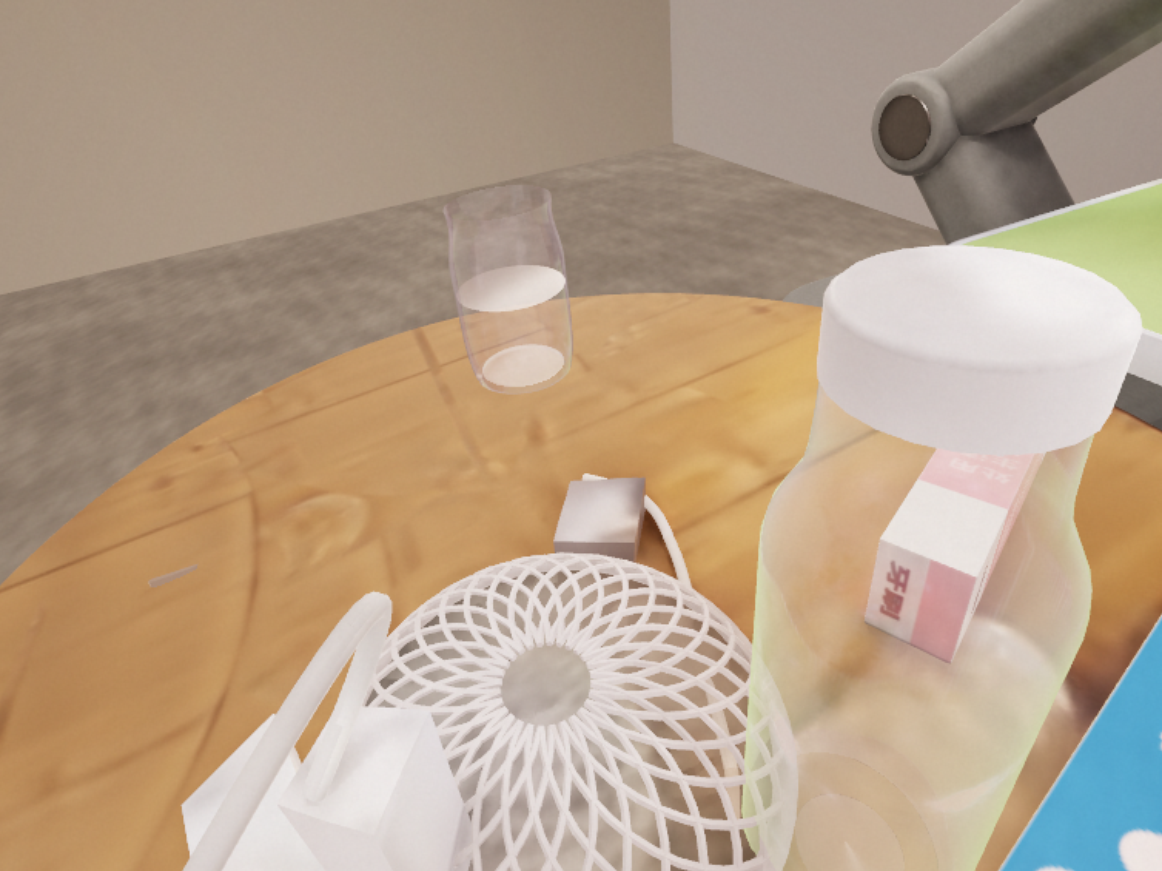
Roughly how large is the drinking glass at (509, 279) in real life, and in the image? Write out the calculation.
Real size ≈ 15.2 cm
Endpoints: (494, 188), (528, 392)
Size in the image = √((528 - 494)² + (392 - 188)²) = 207 px
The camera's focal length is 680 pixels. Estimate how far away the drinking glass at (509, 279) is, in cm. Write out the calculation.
Depth = focal length · real size / size in the image = 680 · 15.2 / 207 = 49.9 cm
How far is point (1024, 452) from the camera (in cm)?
11.4
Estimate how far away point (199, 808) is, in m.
0.243
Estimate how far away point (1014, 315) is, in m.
0.117
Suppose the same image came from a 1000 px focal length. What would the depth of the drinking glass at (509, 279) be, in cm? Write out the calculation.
Depth = focal length · real size / size in the image = 1000 · 15.2 / 207 = 73.4 cm
